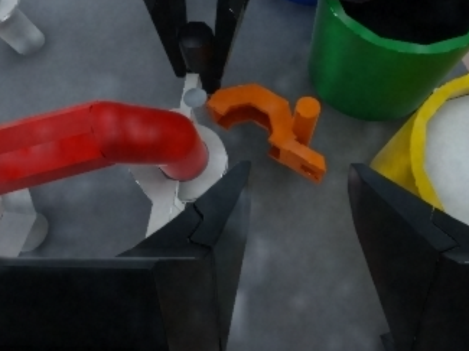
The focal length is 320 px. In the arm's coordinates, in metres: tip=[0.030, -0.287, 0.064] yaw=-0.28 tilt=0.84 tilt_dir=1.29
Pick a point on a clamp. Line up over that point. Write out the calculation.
Clamp: pixel (194, 106)
Going straight down, the gripper lands at: (287, 216)
Offset right in the picture ~ -0.050 m
Offset up in the picture ~ 0.048 m
Picture right, in the arm's axes = (cos(yaw), sin(yaw)) = (cos(-0.28), sin(-0.28)) = (0.961, -0.276)
Picture up, in the arm's axes = (-sin(yaw), cos(yaw)) = (0.276, 0.961)
Move = offset right * picture right + offset up * picture up = -0.050 * (0.961, -0.276) + 0.048 * (0.276, 0.961) = (-0.035, 0.060) m
Goal = tip + move = (0.030, -0.287) + (-0.035, 0.060) = (-0.005, -0.227) m
Length of the move = sqrt((-0.035)**2 + 0.060**2) = 0.069 m
Lined up to begin with (within 0.02 m)? 0.069 >= 0.02, so no
